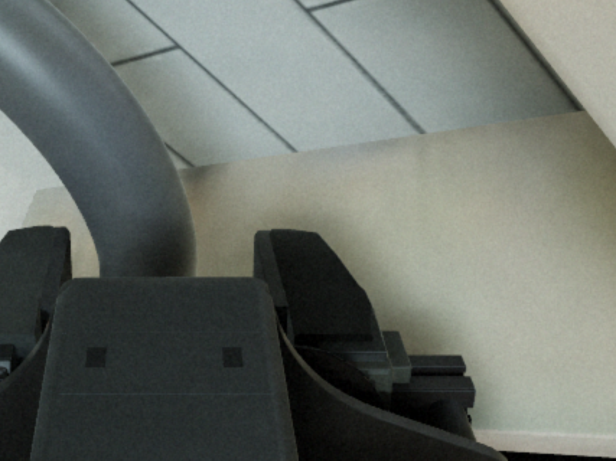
Looking at the gripper, is the spot at pixel 436,28 off to its left or its right? Answer: From what I can see, right.
How far is the spot at pixel 436,28 from where the picture was taken in millimeters? Answer: The depth is 215 mm.
From the tips of the fingers, how far forward along the approach axis is the spot at pixel 179,117 in millimeters? Answer: Around 74 mm forward.
How far must I translate sideways so my jaws align with the spot at pixel 179,117 in millimeters? Answer: My estimate is 4 mm to the right.
In the wrist-mounted camera's frame, is an up or a down shift needed to point at the spot at pixel 436,28? Answer: Up, in the image.
